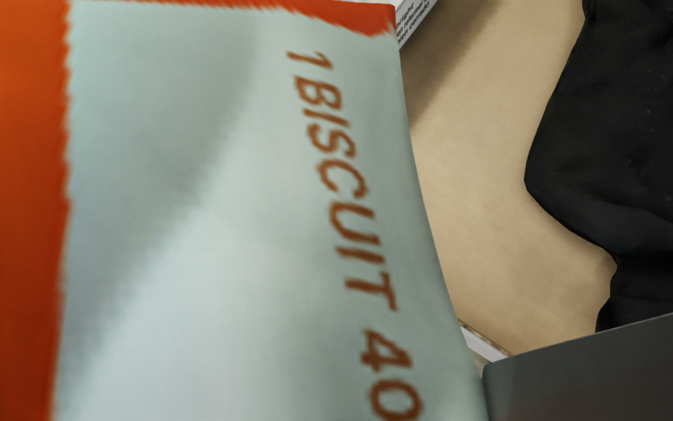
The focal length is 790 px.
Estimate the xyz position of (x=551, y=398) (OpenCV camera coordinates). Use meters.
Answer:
(0.020, 0.017, 0.072)

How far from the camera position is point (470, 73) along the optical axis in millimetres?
351

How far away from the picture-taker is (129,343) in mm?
77

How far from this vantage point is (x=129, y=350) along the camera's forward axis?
0.250 feet

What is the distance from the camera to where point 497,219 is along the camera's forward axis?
12.87 inches

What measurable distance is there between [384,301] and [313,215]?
0.045ft

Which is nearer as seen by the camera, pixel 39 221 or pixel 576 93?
pixel 39 221

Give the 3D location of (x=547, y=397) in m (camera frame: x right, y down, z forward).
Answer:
(0.019, 0.017, 0.073)

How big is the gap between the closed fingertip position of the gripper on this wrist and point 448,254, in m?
0.225

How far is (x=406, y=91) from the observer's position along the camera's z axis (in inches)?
13.63

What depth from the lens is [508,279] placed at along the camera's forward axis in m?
0.318

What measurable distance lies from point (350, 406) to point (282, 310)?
0.043ft

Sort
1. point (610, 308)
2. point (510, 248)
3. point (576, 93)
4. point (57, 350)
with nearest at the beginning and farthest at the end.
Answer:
point (57, 350) → point (610, 308) → point (510, 248) → point (576, 93)

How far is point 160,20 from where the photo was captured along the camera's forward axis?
0.097 meters

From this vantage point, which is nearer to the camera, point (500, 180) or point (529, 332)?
point (529, 332)

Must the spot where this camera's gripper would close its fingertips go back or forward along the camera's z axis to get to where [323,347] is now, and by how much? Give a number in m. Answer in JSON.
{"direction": "back", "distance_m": 0.018}

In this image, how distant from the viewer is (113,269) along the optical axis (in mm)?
78

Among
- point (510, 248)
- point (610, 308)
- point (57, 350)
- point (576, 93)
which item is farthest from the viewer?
point (576, 93)

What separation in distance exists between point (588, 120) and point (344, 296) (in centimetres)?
27.0

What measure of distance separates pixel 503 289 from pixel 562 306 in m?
0.024

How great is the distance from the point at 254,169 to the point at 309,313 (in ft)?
0.061

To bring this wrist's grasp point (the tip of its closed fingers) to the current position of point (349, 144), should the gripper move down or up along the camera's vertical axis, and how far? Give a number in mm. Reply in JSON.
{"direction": "up", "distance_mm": 33}

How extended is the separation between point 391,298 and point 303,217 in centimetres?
1.5

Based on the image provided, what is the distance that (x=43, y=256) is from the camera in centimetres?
7.4

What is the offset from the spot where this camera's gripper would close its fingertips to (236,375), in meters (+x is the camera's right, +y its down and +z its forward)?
(0.006, -0.008, -0.025)

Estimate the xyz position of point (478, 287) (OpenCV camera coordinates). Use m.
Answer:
(0.057, 0.031, 0.316)

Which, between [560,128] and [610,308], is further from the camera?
[560,128]
